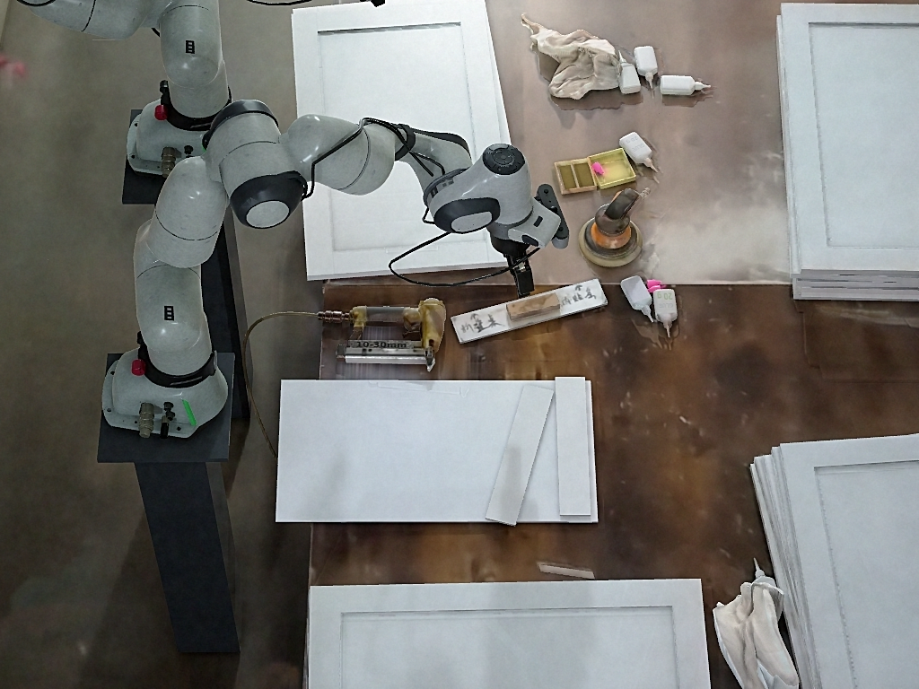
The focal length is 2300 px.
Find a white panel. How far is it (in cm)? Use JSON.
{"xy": [408, 475], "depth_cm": 404.4}
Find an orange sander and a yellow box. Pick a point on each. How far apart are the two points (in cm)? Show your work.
Orange sander: pixel (611, 243), depth ≈ 429.8 cm
Yellow box: pixel (615, 169), depth ≈ 444.4 cm
Difference across the image ≈ 15.2 cm
Depth difference = 444.4 − 429.8 = 14.6 cm
Straight-line distance = √(difference across the image² + depth difference²) = √(15.2² + 14.6²) = 21.1 cm
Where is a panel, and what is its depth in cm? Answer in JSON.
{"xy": [774, 457], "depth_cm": 398.6}
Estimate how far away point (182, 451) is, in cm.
407.5
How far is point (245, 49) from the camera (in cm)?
574.7
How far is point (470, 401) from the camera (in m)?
4.135
